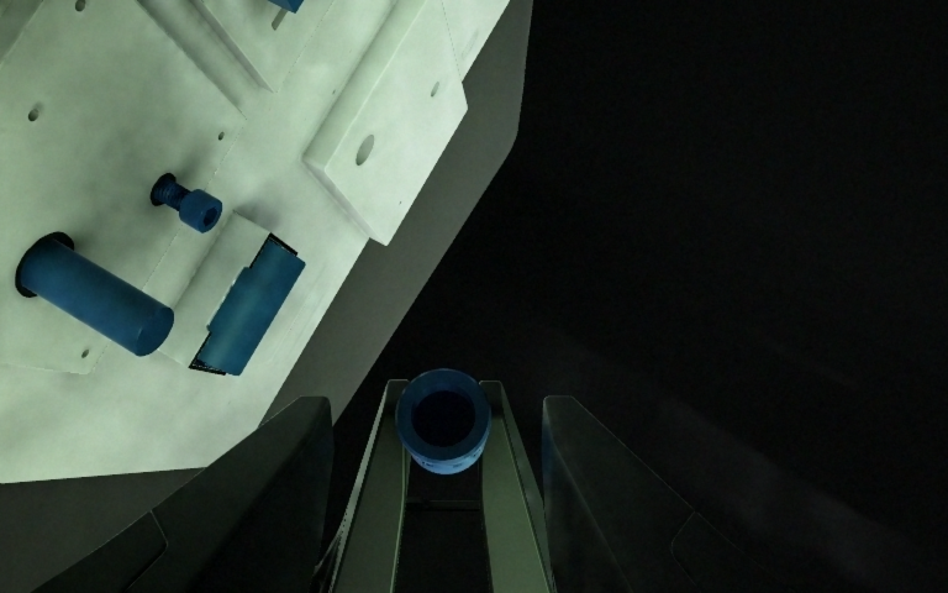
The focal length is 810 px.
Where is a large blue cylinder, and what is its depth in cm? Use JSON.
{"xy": [235, 342], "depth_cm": 34.3}
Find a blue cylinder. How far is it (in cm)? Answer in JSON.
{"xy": [104, 314], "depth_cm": 22.9}
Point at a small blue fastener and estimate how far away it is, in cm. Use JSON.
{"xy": [189, 203], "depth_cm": 26.8}
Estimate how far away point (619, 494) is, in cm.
8.8
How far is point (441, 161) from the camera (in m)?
0.61
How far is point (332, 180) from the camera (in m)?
0.39
